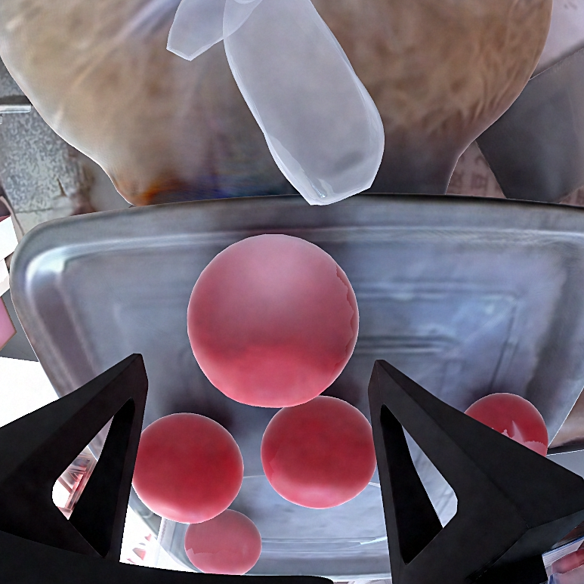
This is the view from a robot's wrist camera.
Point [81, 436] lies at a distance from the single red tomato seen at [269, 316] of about 5.6 cm.
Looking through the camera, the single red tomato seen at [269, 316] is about 9.9 cm away.
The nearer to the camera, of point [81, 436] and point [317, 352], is point [81, 436].
